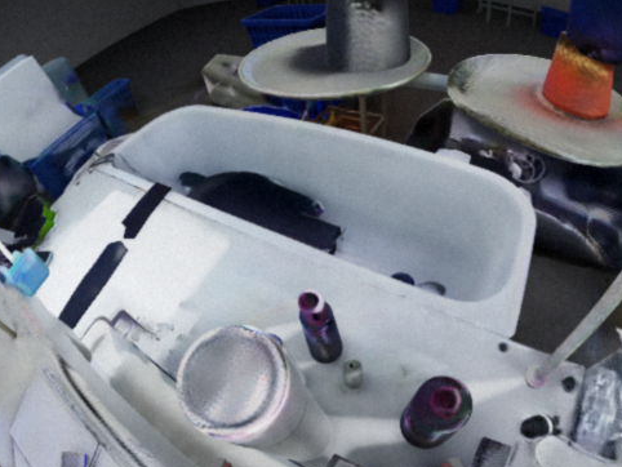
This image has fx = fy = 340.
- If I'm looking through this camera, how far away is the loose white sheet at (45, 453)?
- 12.0 centimetres
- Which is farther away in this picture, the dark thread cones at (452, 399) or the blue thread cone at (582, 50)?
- The dark thread cones
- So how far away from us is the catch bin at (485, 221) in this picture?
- 58.3 centimetres
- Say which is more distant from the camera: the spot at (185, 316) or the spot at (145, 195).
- The spot at (145, 195)
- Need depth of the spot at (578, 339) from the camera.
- 21.2 centimetres
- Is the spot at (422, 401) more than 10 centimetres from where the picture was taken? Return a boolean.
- True
